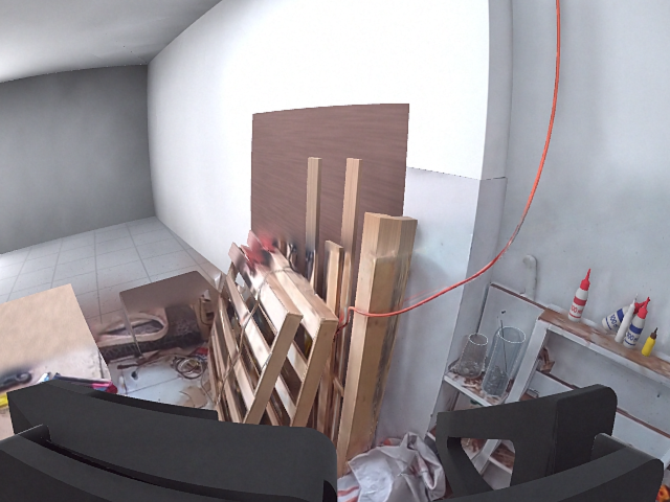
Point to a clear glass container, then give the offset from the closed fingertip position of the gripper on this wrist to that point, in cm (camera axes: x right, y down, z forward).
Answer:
(494, 382), offset (46.5, 30.7, 72.8)

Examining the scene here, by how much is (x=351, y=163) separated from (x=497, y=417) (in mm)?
1080

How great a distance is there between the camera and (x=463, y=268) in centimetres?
85.7

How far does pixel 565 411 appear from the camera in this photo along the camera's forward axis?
53mm

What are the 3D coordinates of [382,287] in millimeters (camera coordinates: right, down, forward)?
(133, 101, 934)

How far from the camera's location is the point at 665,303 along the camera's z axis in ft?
1.80

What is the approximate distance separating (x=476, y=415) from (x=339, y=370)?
1333 mm

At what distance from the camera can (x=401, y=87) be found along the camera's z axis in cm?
139.4

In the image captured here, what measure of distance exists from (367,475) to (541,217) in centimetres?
106.3

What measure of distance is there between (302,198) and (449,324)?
1.06m

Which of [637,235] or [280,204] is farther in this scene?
[280,204]

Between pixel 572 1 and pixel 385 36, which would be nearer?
pixel 572 1

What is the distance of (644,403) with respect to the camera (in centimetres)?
57.6

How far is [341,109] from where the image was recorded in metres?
1.32

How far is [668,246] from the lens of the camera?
531mm

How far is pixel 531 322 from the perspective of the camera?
2.752ft

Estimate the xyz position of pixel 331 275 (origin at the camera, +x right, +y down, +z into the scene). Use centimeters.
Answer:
(-1.3, 8.4, 115.6)

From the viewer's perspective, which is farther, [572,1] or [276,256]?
[276,256]
